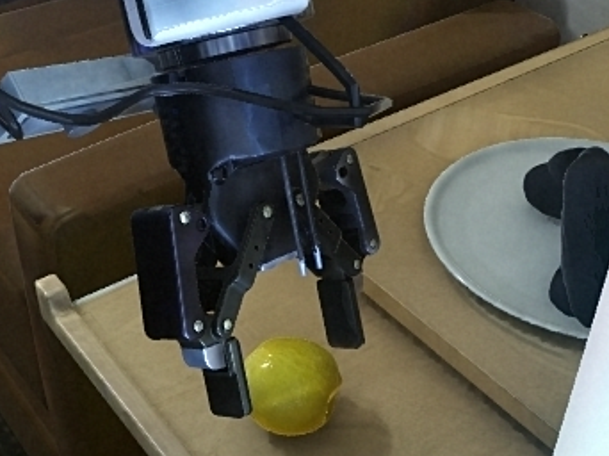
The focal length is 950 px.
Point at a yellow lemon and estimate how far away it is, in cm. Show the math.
Pixel: (275, 380)
Edge pixels: (289, 337), (299, 434)
Size in the image = √((299 − 289)² + (434 − 337)²) = 98 px
Real size ≈ 6.7 cm
Distance = focal length × real size / size in the image = 950 × 6.7 / 98 = 64.9 cm
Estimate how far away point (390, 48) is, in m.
1.105
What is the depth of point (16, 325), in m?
1.170
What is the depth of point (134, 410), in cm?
69.1
